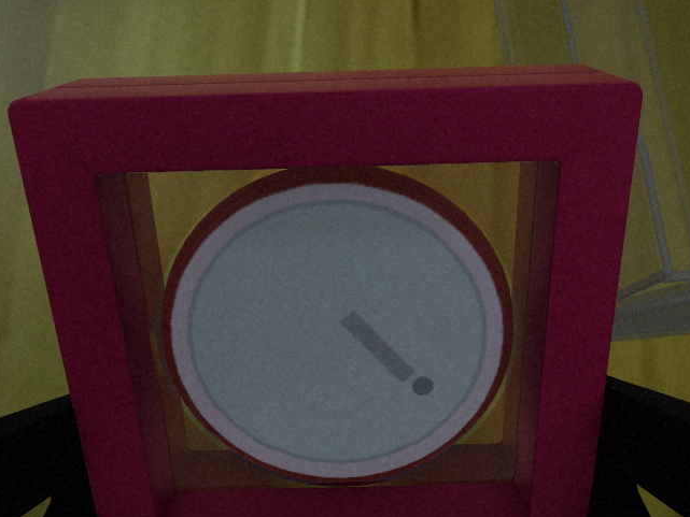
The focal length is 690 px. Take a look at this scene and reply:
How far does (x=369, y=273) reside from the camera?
0.287 feet

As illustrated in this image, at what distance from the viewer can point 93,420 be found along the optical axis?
0.087 metres

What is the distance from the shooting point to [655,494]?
0.073 m

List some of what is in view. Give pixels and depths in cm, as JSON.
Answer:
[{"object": "pink box", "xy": [431, 437], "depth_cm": 9.7}]

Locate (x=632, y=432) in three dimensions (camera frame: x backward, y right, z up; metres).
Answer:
(-0.078, 0.033, -0.020)

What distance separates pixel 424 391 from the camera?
3.69 inches

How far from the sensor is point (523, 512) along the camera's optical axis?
0.311 feet

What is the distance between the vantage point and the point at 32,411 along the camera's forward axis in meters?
0.084

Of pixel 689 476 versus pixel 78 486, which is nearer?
pixel 689 476

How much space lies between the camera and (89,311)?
0.268ft

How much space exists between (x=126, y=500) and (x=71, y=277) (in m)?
0.033

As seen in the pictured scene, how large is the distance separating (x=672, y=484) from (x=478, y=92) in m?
0.045

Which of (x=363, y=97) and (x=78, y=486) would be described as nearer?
(x=363, y=97)

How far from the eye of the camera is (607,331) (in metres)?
0.082

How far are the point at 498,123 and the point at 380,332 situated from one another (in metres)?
0.032

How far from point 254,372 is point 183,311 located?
0.042 feet

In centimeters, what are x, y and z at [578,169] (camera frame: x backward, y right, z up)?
(-7.5, 2.6, 1.0)
